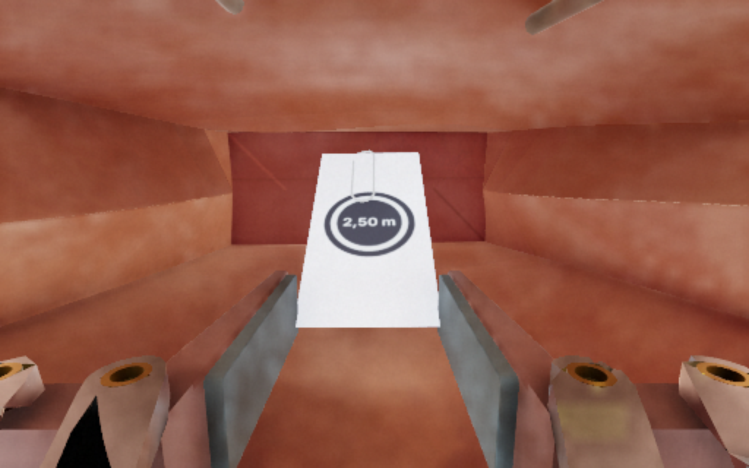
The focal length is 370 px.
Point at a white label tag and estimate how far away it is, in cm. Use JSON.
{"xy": [344, 278], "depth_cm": 12.9}
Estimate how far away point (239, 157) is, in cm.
33.7
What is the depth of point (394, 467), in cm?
9.3
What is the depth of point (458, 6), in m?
0.07
